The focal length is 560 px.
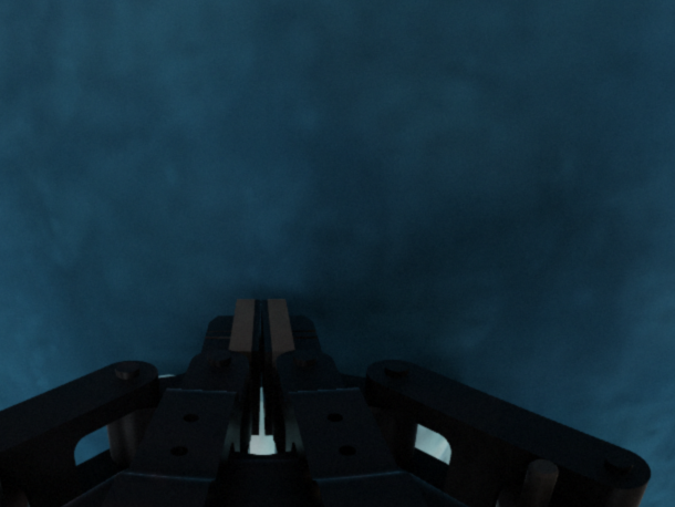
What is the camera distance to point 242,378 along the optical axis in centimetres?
10.6

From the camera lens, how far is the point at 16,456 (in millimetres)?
76

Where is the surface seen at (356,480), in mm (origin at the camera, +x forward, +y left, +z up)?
(66, -3, -28)

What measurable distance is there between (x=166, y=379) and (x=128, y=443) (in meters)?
0.017

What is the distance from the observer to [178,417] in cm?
8.1

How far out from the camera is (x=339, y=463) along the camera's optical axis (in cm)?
7.3

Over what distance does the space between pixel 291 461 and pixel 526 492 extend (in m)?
0.038

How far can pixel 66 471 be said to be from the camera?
0.281 ft

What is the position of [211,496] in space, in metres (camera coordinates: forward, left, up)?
(0.065, 0.015, -0.030)

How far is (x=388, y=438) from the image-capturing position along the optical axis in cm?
10.8

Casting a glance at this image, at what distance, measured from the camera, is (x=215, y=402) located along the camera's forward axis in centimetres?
8.7

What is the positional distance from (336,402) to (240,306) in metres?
0.063

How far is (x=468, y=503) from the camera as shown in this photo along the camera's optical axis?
0.309 ft

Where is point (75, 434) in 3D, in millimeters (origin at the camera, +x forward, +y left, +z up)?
(87, 45, -32)

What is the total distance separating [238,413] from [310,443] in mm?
22

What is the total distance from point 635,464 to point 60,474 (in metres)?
0.097

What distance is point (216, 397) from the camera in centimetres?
8.8

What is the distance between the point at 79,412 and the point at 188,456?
2.9 cm
